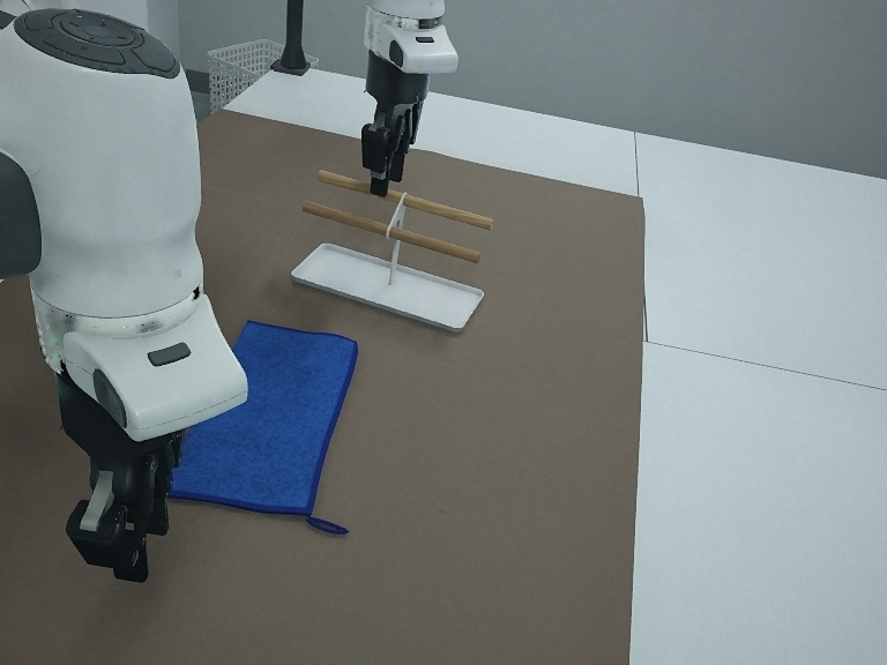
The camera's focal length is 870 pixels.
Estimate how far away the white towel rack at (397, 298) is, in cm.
112.5
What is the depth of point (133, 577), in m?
0.58
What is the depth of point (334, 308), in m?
1.12
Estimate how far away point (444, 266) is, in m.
1.25
